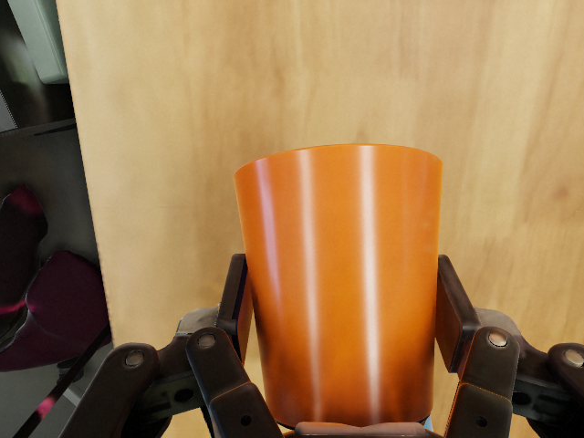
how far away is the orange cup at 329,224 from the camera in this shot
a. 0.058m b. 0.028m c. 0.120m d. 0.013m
c
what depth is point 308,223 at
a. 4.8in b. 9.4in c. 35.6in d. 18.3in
a
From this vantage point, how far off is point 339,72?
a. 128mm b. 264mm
b
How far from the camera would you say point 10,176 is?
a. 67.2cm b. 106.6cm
b
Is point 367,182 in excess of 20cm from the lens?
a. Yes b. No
b
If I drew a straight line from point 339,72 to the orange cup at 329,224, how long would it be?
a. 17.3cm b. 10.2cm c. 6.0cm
a
